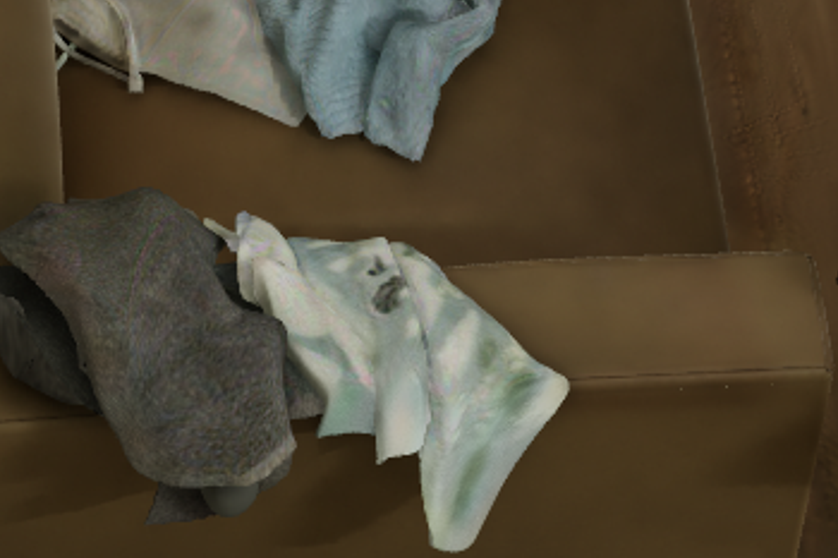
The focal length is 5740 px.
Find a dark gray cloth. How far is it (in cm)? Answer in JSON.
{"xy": [108, 286], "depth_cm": 376.6}
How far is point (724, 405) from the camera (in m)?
3.916
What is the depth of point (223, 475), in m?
3.755
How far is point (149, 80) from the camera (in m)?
4.290
